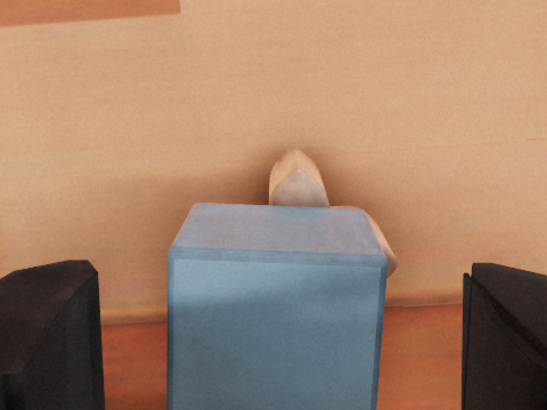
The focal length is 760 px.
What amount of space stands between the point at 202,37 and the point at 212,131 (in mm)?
18

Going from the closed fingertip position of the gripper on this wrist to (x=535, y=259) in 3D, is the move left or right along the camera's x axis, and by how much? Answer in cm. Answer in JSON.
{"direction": "right", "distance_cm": 5.2}

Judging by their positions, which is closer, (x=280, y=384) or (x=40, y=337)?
(x=40, y=337)

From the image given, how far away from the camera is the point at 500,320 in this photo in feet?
0.298

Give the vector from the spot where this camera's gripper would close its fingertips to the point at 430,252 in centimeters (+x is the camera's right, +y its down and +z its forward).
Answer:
(3.1, -1.0, 4.3)

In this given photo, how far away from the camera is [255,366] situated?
0.331ft

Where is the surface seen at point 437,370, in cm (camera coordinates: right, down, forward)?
(3.4, 3.5, 16.0)

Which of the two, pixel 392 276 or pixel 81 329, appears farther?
pixel 392 276

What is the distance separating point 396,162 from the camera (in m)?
0.150

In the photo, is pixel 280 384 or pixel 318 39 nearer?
pixel 280 384

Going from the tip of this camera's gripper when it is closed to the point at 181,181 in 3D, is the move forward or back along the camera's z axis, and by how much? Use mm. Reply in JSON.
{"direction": "forward", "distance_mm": 40}

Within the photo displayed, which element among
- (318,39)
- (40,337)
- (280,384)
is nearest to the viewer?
(40,337)

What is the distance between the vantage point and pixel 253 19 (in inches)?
5.67

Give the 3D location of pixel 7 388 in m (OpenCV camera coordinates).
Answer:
(-0.025, 0.017, 0.072)

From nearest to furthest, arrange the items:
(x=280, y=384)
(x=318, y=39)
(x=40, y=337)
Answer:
(x=40, y=337), (x=280, y=384), (x=318, y=39)

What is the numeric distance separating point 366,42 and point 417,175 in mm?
28

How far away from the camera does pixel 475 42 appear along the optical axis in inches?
5.70

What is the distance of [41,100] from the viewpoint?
0.147 m

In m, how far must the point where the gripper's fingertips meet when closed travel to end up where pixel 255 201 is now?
0.046

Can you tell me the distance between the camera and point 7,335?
8.0cm

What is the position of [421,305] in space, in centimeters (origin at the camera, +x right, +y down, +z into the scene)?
(3.0, 2.1, 15.6)

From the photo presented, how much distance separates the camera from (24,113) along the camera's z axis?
14.8cm

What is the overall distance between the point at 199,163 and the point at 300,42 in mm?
31

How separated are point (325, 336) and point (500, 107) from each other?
7.1 cm

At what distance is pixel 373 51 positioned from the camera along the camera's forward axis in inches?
5.72

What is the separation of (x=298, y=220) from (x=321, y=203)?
0.011 metres

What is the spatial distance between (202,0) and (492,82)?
5.8cm
